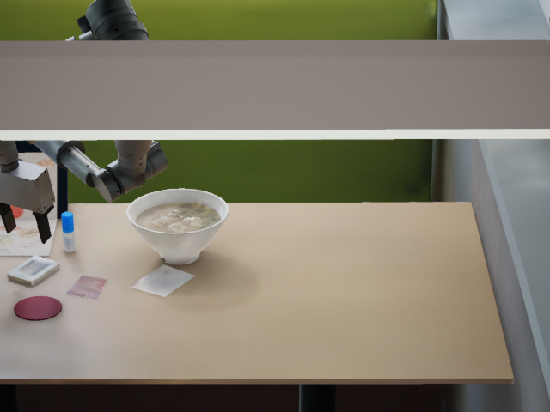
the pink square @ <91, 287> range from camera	3.51 m
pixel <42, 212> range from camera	3.43 m
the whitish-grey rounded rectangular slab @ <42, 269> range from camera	3.56 m
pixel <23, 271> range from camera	3.55 m
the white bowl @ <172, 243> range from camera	3.52 m
